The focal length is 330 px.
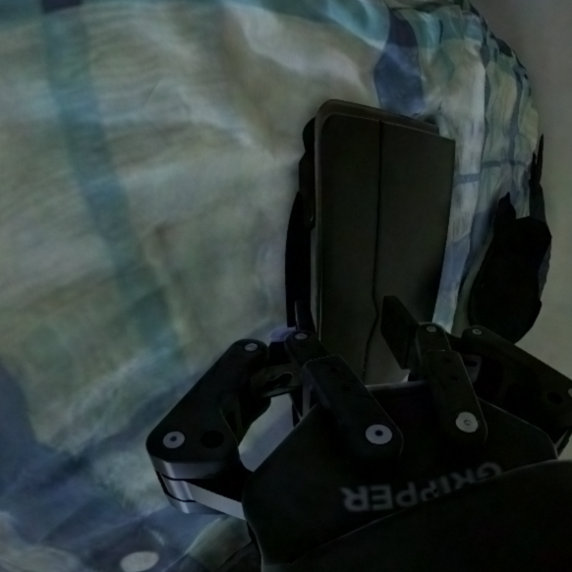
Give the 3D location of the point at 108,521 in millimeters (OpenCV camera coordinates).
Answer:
(-99, 130, 128)

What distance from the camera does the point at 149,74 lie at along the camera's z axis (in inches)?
3.36

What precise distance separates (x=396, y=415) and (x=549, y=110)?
1.292 metres

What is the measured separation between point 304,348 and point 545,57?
51.60 inches

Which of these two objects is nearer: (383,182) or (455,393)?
(455,393)

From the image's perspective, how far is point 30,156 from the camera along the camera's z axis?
0.235ft

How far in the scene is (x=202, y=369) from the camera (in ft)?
0.503

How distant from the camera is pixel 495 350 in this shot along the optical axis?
0.329 ft

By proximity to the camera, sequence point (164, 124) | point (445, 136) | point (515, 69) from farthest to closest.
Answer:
point (515, 69) → point (445, 136) → point (164, 124)

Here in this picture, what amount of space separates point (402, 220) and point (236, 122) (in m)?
0.159

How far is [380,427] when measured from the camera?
0.217ft

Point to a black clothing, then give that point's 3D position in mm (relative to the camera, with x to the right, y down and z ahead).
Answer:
[495, 301], at (339, 22, 451)

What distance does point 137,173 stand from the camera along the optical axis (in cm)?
9.6

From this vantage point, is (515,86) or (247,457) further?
(515,86)

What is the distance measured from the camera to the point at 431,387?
0.274ft

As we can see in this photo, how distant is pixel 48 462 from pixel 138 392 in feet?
0.177

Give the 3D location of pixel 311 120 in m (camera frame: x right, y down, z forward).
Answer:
(0.013, -0.084, 0.151)

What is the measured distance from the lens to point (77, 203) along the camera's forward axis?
0.281 ft
